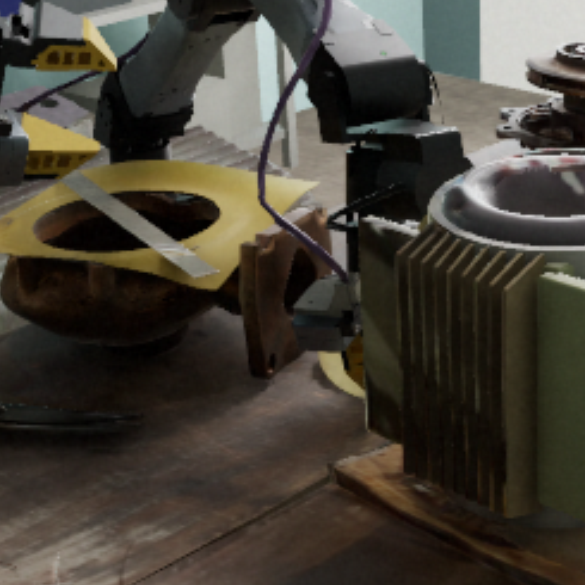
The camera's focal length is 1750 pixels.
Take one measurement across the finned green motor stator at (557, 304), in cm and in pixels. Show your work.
True size ≈ 27.4 cm
Edge pixels: (550, 527), (562, 148)
Size in the image = √((562 − 550)² + (527 − 148)²) = 379 px
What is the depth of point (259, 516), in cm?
124.0
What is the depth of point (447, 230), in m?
1.167
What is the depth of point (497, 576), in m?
1.161
